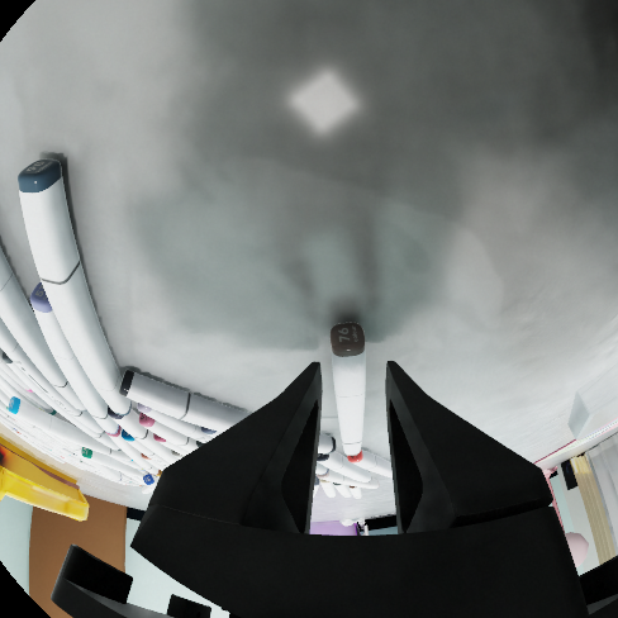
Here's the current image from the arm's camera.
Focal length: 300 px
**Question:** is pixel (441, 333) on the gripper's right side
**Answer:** Yes.

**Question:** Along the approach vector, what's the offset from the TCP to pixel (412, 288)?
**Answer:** It's 0.9 centimeters.

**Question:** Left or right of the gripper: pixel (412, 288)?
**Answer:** I'd say right.

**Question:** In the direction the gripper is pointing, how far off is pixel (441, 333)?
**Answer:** 2.1 centimeters from the fingertips.

